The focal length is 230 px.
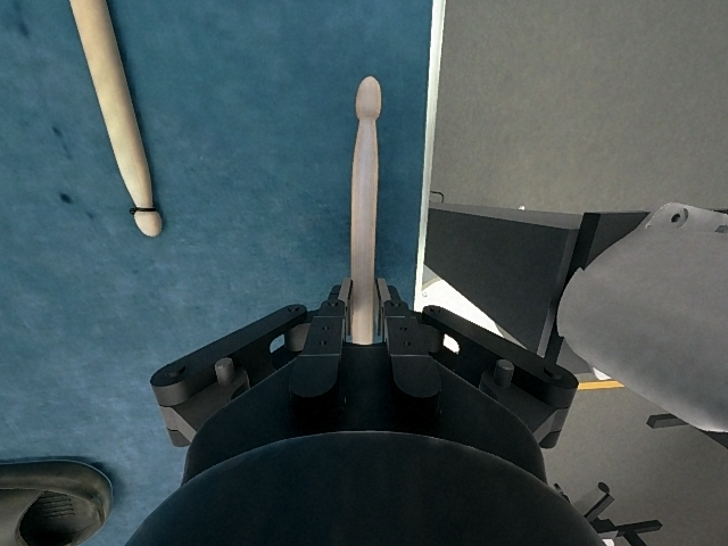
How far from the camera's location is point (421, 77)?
0.16 meters

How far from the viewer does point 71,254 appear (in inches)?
6.89

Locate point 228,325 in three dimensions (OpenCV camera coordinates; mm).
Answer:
(-120, 47, 206)

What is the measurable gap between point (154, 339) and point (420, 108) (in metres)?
0.28

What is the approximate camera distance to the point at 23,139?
15.1 cm

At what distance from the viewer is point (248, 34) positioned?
0.477 ft

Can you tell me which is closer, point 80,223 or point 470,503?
point 470,503

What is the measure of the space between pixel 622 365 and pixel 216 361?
296 millimetres

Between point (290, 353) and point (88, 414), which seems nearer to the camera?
point (290, 353)

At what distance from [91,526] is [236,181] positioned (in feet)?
1.26

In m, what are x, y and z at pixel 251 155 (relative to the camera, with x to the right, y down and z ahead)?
(-0.079, -0.083, 0.166)

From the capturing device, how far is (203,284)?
19.3cm

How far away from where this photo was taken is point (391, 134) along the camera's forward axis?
171 millimetres

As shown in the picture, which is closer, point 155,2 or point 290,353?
point 290,353

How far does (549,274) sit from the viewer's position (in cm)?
23.7

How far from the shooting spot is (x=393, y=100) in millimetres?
164

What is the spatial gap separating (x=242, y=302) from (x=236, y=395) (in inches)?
5.56
